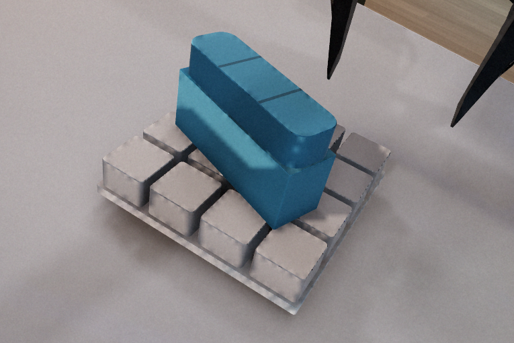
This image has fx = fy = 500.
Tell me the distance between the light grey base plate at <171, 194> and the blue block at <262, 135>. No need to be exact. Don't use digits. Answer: Six centimetres
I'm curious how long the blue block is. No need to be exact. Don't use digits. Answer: Ten centimetres
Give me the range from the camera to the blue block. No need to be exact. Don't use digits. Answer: Twenty-three centimetres
